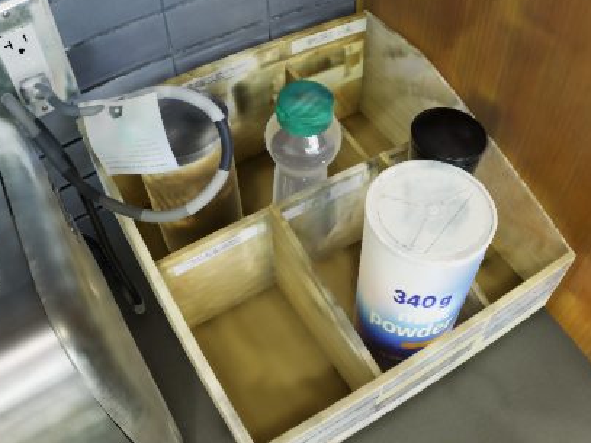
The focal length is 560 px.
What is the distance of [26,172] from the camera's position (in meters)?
0.321

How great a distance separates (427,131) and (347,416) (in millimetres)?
212

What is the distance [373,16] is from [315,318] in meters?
0.300

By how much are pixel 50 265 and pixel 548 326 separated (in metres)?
0.412

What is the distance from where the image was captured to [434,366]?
400mm

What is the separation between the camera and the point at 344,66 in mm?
569

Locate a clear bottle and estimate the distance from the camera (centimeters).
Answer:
[298,116], 37.1 centimeters

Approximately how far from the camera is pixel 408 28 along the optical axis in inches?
19.29

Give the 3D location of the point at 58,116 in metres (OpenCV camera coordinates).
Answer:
(-0.210, -0.095, 0.466)

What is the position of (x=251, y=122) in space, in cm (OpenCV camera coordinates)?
(-4.4, -9.9, 55.8)

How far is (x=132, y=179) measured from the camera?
1.716 ft

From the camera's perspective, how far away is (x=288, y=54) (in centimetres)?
51.9

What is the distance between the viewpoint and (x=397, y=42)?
1.673 ft

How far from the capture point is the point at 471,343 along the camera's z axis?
41.2cm
